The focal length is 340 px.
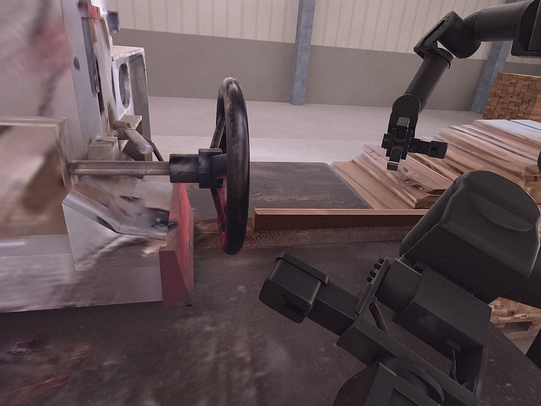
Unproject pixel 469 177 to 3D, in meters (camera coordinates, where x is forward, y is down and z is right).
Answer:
(0.306, -0.023, 0.181)

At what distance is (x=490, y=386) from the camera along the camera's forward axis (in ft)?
1.309

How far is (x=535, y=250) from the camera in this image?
0.881 ft

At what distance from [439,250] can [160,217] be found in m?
0.327

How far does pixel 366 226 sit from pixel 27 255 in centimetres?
54.1

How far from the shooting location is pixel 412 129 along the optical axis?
979 millimetres

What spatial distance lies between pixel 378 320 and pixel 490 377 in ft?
0.804

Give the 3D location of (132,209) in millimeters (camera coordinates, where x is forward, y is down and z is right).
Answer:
(438, 8, -180)

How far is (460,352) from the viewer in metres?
0.278

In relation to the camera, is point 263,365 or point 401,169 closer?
point 263,365

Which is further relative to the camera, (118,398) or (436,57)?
(436,57)

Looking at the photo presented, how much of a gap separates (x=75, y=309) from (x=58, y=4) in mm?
369

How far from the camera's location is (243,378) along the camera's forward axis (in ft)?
1.259

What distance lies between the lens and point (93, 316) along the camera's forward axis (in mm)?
449

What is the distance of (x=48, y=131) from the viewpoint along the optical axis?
362mm

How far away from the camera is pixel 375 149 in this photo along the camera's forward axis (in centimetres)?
151.8

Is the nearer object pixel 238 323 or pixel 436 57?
pixel 238 323
